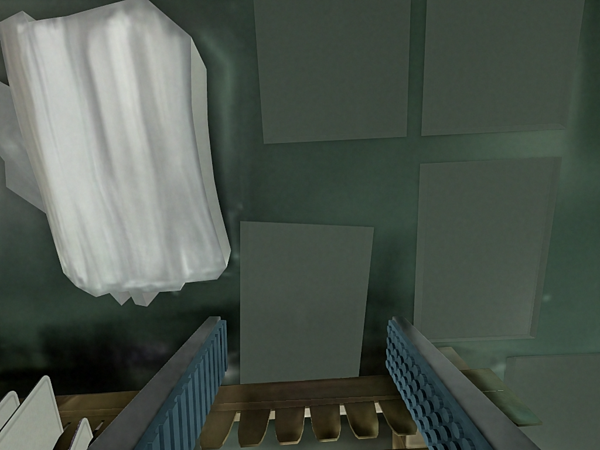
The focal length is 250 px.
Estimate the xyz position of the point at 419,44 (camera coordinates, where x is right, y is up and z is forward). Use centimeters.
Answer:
(5.0, 7.6, 10.6)

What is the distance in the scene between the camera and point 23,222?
12.0 cm

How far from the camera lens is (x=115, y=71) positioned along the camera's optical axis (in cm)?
8.7

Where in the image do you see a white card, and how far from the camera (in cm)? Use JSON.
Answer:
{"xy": [81, 442], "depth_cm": 8.9}

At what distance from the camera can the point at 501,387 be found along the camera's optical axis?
4.05 inches

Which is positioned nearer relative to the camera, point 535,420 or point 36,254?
point 535,420

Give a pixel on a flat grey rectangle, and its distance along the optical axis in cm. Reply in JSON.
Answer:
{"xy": [300, 285], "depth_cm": 12.4}

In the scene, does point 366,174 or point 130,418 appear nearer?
point 130,418

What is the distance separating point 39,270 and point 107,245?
0.059 meters

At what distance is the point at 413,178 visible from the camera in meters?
0.116

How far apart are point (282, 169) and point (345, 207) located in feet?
0.115

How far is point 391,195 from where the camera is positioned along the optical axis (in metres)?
0.118

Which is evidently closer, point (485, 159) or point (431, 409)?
point (431, 409)

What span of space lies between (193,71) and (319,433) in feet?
0.456

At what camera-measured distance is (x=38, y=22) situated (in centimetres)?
8.5

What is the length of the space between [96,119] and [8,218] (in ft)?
0.265

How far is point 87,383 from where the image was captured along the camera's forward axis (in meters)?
0.137

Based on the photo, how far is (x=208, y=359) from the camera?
0.087 meters

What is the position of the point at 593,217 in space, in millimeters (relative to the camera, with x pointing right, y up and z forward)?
(140, 4, 119)
